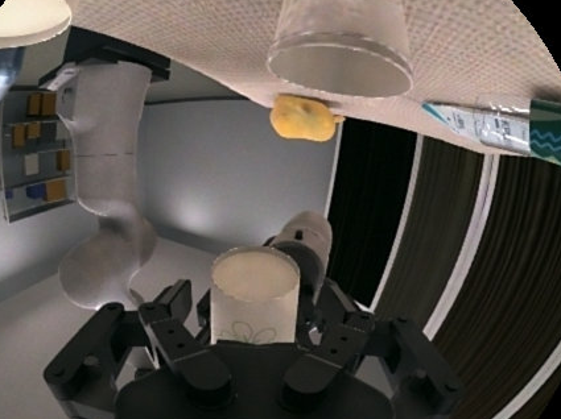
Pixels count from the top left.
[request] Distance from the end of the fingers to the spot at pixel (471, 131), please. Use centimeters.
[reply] 38.8 centimeters.
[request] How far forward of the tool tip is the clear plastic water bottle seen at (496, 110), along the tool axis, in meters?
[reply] 0.006 meters.
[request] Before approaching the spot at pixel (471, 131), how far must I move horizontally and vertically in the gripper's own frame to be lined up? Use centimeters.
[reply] Right 32.7 centimeters, then up 17.5 centimeters.
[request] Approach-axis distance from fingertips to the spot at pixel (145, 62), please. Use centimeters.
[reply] 17.1 centimeters.
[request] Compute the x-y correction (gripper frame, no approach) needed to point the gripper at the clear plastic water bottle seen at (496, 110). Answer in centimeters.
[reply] Right 24.4 centimeters, then up 16.5 centimeters.
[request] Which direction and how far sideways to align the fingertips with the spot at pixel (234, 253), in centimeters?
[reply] Left 1.6 centimeters.
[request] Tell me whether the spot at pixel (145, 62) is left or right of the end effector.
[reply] Left.
